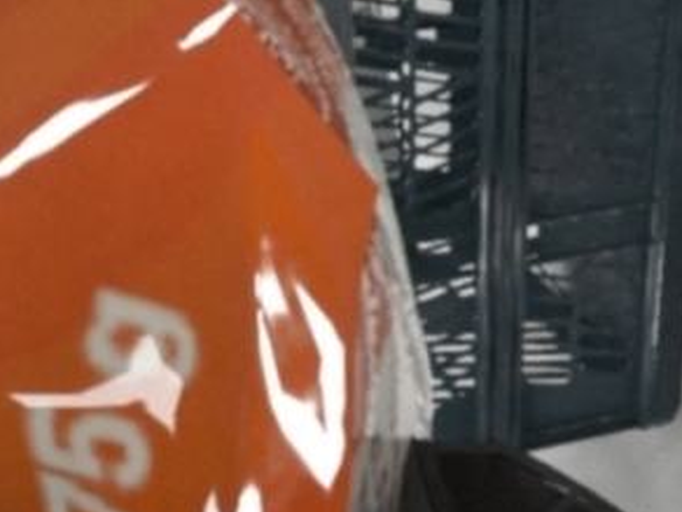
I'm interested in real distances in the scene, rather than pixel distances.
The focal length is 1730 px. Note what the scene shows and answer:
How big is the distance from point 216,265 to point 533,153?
650mm

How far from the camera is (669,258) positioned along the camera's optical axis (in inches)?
23.63

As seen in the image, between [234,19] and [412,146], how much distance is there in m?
0.484

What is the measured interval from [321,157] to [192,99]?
0.045ft

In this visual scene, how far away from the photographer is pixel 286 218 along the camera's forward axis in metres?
0.071

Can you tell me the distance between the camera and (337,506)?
0.071 metres

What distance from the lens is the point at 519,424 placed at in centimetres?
61.3

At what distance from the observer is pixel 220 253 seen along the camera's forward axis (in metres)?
0.080

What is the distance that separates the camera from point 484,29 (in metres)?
0.546

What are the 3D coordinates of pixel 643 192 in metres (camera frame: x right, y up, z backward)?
(0.102, 0.021, -0.595)

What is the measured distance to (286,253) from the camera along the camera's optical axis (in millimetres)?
72

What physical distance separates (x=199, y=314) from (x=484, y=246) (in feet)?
1.633

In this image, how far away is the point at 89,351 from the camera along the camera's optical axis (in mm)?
85

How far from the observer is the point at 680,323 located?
61.5 centimetres

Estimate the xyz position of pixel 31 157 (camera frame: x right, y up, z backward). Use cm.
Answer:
(-1.6, 0.5, -8.8)

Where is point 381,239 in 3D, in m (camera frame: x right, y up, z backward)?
(0.003, 0.001, -0.127)

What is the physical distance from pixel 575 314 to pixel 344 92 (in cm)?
47.6
